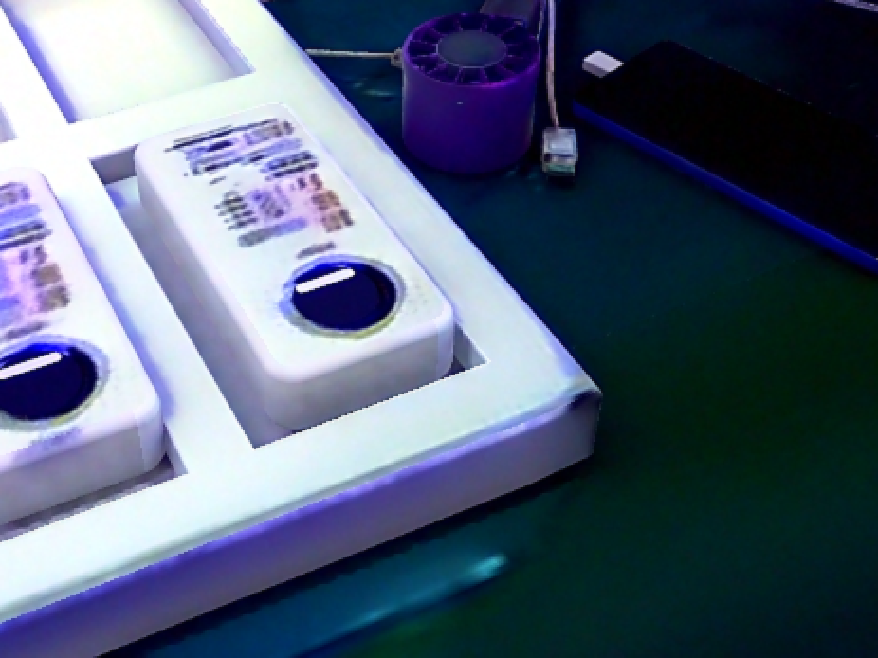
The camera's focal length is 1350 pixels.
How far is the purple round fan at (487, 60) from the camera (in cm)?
57.3
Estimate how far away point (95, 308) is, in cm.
46.5
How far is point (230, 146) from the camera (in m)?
0.532
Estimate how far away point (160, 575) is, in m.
0.400
